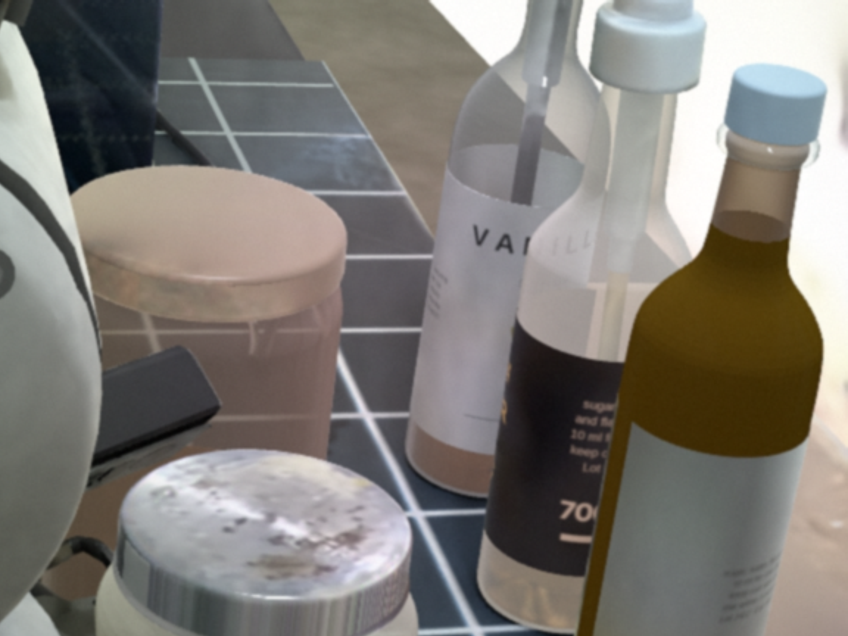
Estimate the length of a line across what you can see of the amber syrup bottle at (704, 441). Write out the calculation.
Real size ~ 7.2 cm
Endpoints: (612, 424), (803, 461)
Size in the image = sqrt((803 - 612)**2 + (461 - 424)**2) = 195 px
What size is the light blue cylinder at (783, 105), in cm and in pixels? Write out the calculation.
Real size ~ 3.3 cm
Endpoints: (728, 95), (822, 113)
Size in the image = sqrt((822 - 728)**2 + (113 - 95)**2) = 96 px
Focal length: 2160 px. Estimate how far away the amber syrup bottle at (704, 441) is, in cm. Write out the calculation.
Distance from the camera = focal length * real size / size in the image = 2160 * 7.2 / 195 = 79.8 cm
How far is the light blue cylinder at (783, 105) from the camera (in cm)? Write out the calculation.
Distance from the camera = focal length * real size / size in the image = 2160 * 3.3 / 96 = 74.2 cm
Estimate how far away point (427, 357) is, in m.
1.050
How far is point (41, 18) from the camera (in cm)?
118.9
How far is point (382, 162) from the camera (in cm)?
145.2
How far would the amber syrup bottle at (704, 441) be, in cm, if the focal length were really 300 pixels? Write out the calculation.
Distance from the camera = focal length * real size / size in the image = 300 * 7.2 / 195 = 11.1 cm
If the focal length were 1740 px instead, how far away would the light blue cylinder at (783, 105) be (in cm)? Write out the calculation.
Distance from the camera = focal length * real size / size in the image = 1740 * 3.3 / 96 = 59.8 cm
